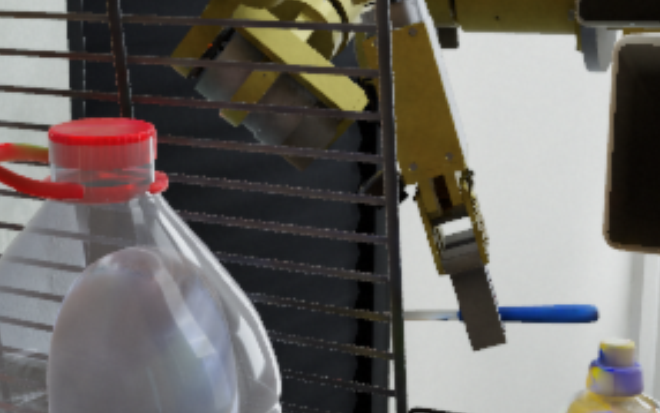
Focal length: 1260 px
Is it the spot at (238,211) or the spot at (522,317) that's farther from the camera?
spot at (238,211)
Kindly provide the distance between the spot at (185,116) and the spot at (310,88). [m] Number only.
0.85
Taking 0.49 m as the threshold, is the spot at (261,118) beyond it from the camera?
Yes
